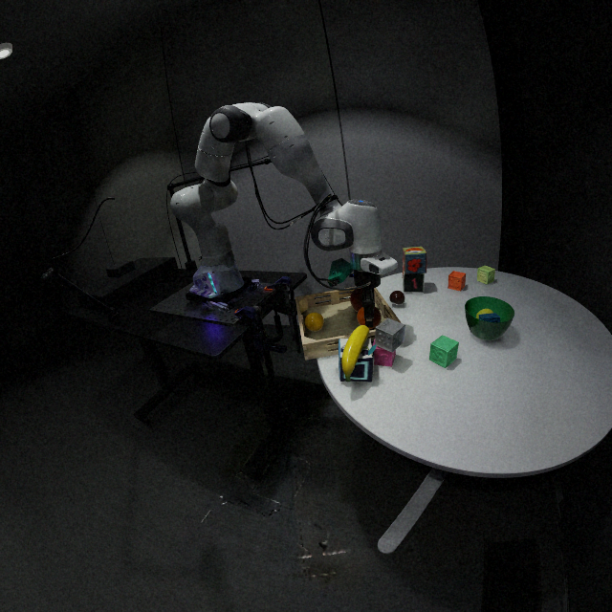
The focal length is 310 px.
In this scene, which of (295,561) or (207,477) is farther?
(207,477)

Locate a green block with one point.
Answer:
(441, 355)

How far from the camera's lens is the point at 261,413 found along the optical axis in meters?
1.65

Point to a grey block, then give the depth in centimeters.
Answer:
(391, 340), 70.6 centimeters

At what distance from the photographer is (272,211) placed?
2033mm

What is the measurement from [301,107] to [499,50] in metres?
1.30

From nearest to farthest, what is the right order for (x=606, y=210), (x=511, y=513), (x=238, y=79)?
(x=606, y=210)
(x=511, y=513)
(x=238, y=79)

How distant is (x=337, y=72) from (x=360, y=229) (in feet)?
4.63

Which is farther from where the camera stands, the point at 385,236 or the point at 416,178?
the point at 385,236

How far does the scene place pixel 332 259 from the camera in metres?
2.08

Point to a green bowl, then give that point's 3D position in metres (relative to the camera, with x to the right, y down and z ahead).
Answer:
[505,311], at (0.589, 0.016, 0.777)

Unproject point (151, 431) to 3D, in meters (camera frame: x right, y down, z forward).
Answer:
(-0.924, 0.753, 1.577)

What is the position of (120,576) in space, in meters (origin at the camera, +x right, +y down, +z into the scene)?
(-0.787, 1.148, 0.772)

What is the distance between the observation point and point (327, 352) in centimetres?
82.8

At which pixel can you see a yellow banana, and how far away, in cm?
(351, 347), 66.9 cm

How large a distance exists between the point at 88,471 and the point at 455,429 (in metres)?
1.87

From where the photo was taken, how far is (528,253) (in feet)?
4.98

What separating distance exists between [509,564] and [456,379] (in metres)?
0.86

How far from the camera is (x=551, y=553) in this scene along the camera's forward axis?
0.62 m

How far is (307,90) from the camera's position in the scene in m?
1.57

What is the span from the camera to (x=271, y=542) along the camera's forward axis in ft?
3.17
